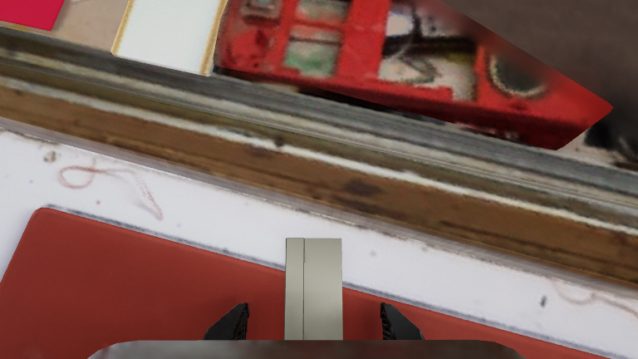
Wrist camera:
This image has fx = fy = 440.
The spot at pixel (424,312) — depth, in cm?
About 15 cm from the camera.
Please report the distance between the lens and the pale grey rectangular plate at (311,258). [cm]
15 cm.
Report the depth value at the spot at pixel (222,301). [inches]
The spot at pixel (222,301) sits about 6 in away.
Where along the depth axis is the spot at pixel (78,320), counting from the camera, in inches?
It's about 6 in away.
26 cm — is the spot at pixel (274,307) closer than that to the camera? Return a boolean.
True
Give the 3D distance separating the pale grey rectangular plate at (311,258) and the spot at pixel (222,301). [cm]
Just about 3 cm.
